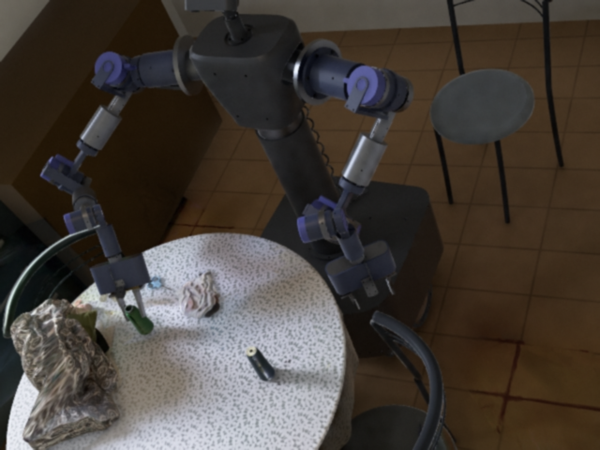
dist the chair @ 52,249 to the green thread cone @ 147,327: 0.51 m
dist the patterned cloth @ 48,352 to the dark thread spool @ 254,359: 0.58 m
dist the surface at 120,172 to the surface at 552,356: 1.90 m
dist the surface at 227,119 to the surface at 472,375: 1.99 m
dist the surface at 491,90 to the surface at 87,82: 1.59 m
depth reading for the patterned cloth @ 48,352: 2.14 m
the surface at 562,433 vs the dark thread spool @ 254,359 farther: the surface at 562,433
